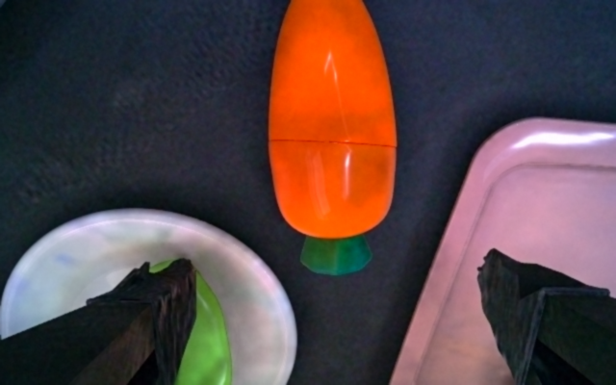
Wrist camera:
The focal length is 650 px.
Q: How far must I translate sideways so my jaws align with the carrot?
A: Right by 4 mm
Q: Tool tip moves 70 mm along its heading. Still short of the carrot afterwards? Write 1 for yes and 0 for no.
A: 0
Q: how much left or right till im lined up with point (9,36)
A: Left by 92 mm
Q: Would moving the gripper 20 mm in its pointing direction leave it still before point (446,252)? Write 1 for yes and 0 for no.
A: 1
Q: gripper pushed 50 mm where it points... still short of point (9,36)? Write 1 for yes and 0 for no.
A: 1
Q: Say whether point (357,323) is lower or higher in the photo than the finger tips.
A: Lower
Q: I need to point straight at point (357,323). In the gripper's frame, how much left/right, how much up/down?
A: Right by 11 mm / down by 69 mm
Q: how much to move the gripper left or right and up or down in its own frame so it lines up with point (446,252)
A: Right by 37 mm / down by 31 mm
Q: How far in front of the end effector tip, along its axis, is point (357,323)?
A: 60 mm
